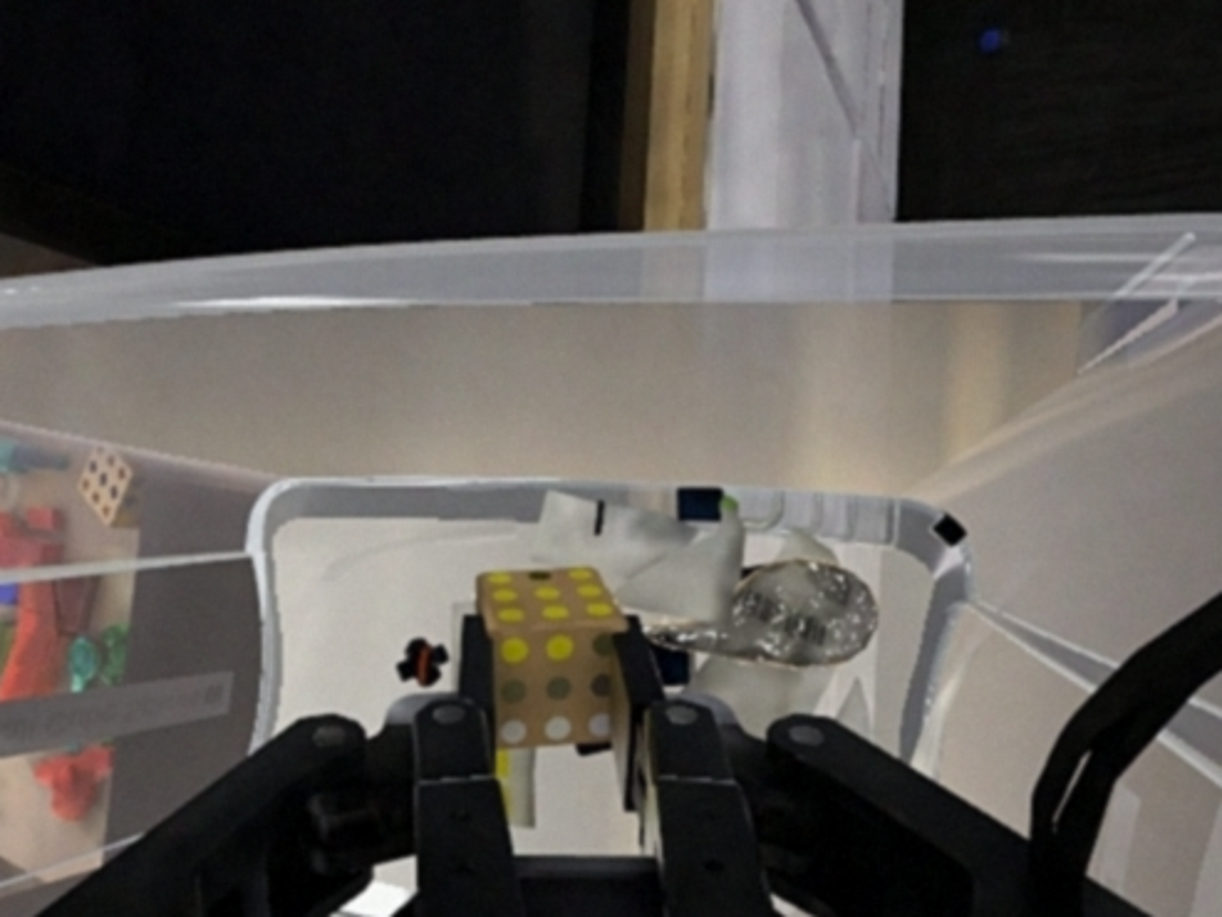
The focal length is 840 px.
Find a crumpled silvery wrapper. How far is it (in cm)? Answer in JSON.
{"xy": [794, 605], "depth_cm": 36.7}
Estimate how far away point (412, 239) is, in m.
0.343
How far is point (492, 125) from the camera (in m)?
0.389
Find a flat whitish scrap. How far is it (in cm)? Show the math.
Pixel: (568, 526)
Edge pixels: (537, 525), (672, 552)
Size in the image = √((672 − 537)² + (552 − 525)²) = 138 px
Real size ≈ 6.8 cm
Depth = focal length × real size / size in the image = 840 × 6.8 / 138 = 41.4 cm
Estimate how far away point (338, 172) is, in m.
0.307
